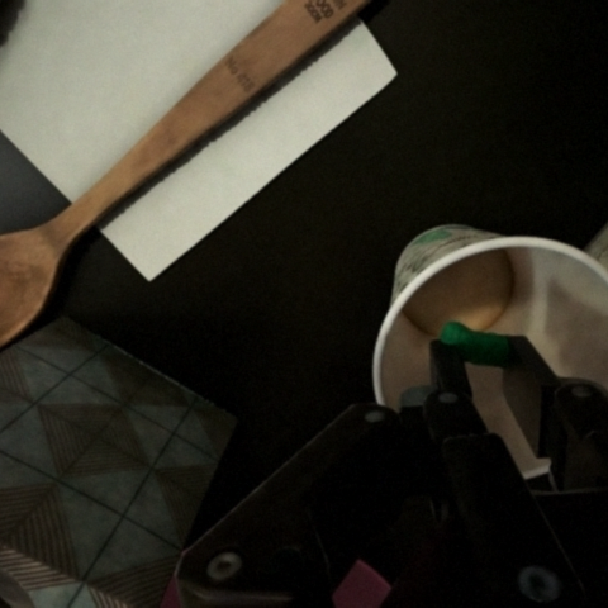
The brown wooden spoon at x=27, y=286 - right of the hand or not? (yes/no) No.
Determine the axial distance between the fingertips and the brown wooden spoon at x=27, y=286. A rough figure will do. 4 in.
